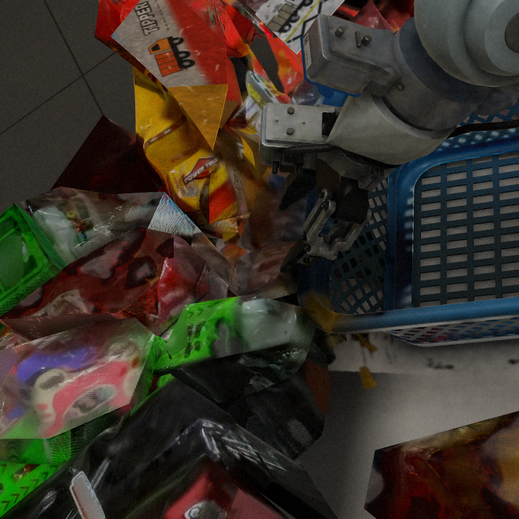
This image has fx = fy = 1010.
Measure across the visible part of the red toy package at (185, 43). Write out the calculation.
Real span ~ 10.1 cm
Opposite edges: (151, 80), (222, 5)
Span in the image = sqrt((222 - 151)**2 + (80 - 5)**2) = 103 px
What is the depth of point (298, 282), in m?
0.90
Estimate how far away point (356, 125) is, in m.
0.70
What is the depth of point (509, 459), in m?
0.78
